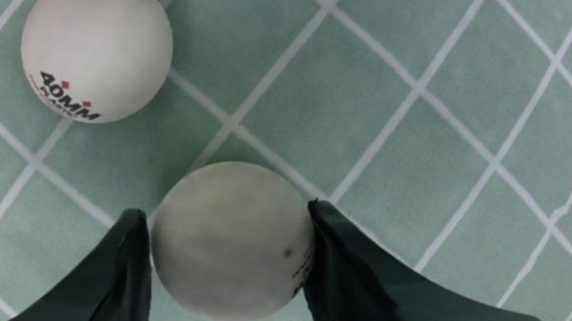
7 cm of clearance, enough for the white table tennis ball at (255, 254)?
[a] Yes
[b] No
[a]
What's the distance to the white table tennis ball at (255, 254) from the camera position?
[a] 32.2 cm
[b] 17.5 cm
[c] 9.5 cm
[c]
